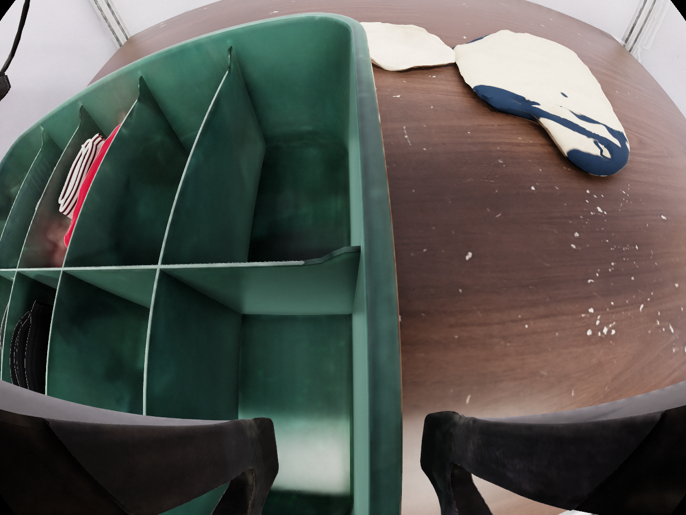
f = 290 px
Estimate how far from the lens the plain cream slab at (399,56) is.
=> 0.205 meters
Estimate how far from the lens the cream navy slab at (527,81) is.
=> 0.179 meters
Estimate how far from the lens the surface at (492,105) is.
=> 0.173 meters
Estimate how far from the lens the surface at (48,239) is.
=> 0.103 meters
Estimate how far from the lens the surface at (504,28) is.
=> 0.249 meters
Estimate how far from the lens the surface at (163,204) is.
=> 0.149 meters
